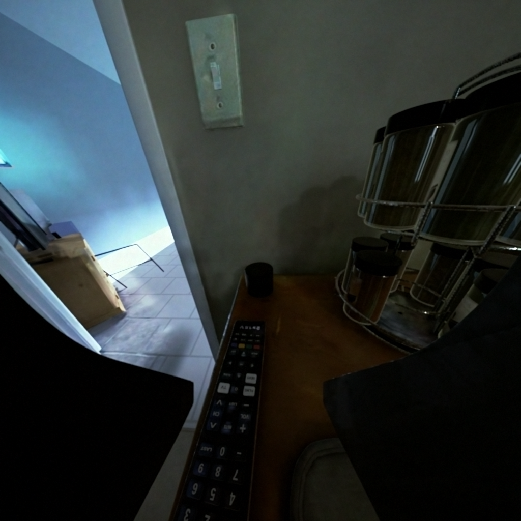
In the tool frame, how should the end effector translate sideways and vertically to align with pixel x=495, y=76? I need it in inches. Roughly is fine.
8 right / 9 up
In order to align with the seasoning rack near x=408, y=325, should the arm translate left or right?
right
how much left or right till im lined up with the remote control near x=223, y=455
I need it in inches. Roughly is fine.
1 left
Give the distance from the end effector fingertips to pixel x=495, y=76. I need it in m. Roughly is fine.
0.30
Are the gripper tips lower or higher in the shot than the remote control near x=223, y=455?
higher
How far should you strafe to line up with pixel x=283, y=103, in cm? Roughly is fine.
4 right
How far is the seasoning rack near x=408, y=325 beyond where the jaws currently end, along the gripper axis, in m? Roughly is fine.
0.12
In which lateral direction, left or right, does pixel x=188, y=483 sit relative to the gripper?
left
